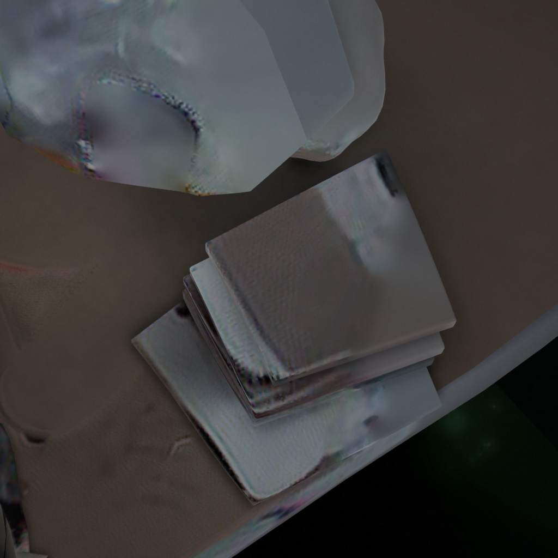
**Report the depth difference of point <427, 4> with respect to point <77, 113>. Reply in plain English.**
Looks like 276mm.

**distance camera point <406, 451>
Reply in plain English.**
Close to 1365mm.

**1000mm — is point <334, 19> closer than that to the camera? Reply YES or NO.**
YES.

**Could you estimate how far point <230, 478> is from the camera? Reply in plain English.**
Estimated at 603mm.

